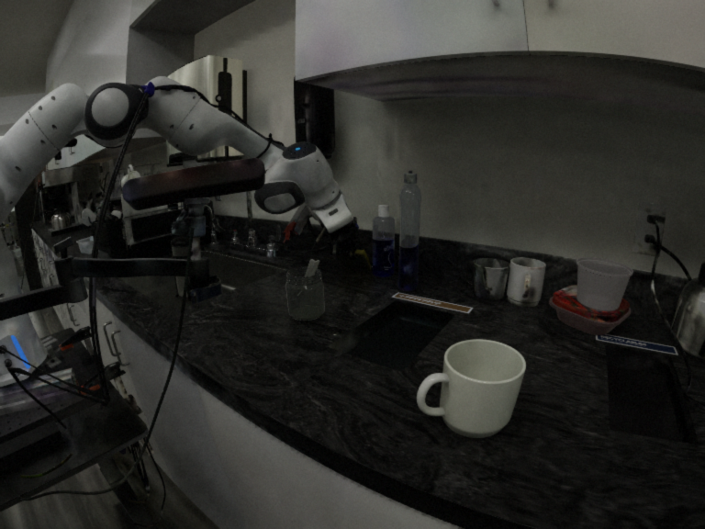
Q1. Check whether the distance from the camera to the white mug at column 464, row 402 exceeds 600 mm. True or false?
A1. False.

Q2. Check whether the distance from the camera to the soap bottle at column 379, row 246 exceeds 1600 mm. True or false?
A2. False.

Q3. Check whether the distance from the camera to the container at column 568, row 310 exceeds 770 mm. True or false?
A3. False.

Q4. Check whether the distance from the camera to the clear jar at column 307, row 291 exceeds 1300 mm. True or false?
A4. False.

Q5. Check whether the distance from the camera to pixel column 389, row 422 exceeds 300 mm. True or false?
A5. True.

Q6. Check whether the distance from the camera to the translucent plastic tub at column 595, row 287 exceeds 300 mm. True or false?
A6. True.

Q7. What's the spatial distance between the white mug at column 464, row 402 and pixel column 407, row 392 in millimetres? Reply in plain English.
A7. Close to 120 mm.

